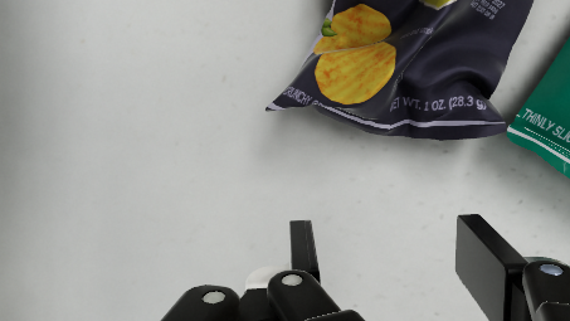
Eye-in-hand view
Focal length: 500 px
Q: Work out how far point (92,106) is from the camera's viewpoint. (in cm) Digits only.
A: 30.2
Q: I want to know how far point (432,93) is from the camera. (in cm) Digits only.
A: 24.5
Q: What distance separates point (235,57) from the camera? (in cm) Digits only.
A: 28.7
Q: From this vantage point, how far off is point (306,160)? (in cm) Digits only.
A: 29.3
Q: What is the direct line distance between point (402,285) and point (92,106)? (in cm) Digits only.
A: 21.5
Q: How far away does point (88,48) sit from the point where this was shot? (in cm) Digits only.
A: 29.6
Q: How far off is point (394,178) from whoever took this picture? (in cm) Digits only.
A: 28.9
